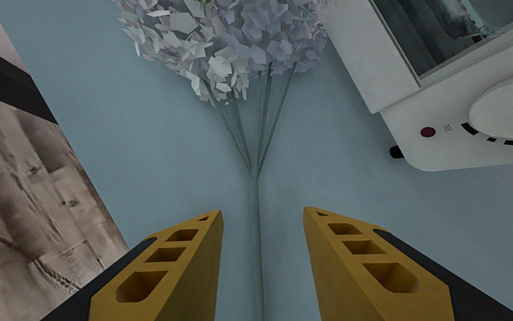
Please estimate the fingertips' distance from point (158, 35). (Unit: cm)
Answer: About 12.6 cm.
Which direction along each gripper axis, and how far, to get the fingertips on point (264, 6) in cm?
Answer: 0.1 cm right; 10.8 cm up; 4.4 cm forward.
left or right of the jaws: point (360, 27)
Answer: Right.
Going 7 cm along the direction the fingers point: short of point (360, 27) still? Reply YES or NO.
Answer: YES.
